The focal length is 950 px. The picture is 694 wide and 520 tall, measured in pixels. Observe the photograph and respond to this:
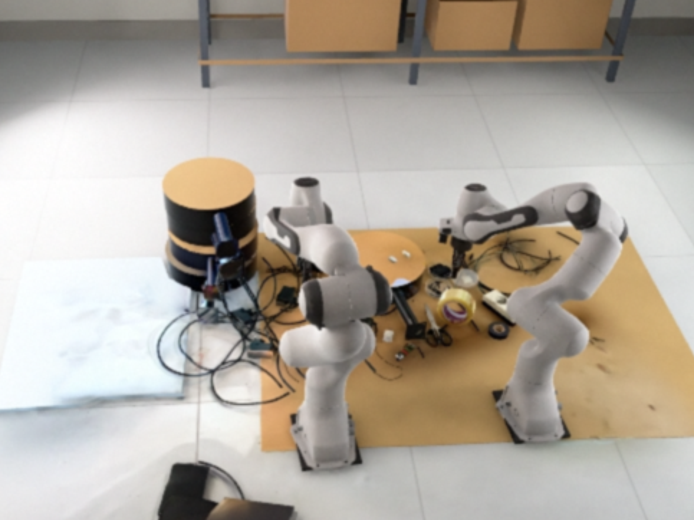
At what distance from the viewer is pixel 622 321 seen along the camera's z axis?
10.406 ft

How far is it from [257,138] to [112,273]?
1023mm

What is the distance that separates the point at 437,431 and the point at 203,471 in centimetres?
68.2

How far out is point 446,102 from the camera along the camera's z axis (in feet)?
13.985

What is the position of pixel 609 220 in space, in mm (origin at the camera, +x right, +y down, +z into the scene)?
(728, -109, 2637)

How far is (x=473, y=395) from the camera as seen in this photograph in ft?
9.403

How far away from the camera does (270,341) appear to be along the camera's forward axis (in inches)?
115.35

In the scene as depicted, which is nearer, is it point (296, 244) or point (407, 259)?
point (296, 244)

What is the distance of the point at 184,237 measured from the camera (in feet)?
10.167

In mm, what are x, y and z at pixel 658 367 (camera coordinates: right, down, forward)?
(984, 338, 3011)

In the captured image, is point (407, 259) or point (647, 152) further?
point (647, 152)

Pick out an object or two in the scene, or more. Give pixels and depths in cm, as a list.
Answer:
- white panel board [122,306]: 306.4 cm
- packing tape roll [457,295]: 304.3 cm
- round drum [211,293]: 297.1 cm

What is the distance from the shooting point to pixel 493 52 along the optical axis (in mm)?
4681

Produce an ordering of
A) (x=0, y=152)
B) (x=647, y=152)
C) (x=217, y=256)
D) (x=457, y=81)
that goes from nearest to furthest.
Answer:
(x=217, y=256) → (x=0, y=152) → (x=647, y=152) → (x=457, y=81)

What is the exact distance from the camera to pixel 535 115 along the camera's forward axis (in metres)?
4.216

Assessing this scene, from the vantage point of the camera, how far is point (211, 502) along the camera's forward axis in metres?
2.474

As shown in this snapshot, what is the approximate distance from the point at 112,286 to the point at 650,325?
1.792 m

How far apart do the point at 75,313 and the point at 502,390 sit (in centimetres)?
137.0
